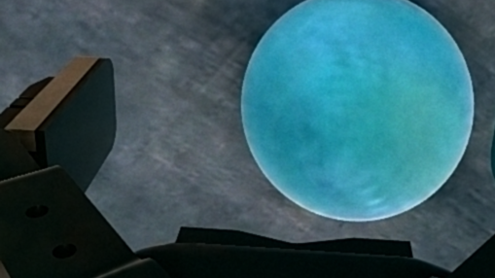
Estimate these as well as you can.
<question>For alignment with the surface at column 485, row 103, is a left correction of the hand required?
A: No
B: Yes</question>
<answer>A</answer>
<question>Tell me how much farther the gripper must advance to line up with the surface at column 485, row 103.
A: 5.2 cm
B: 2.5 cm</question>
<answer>A</answer>
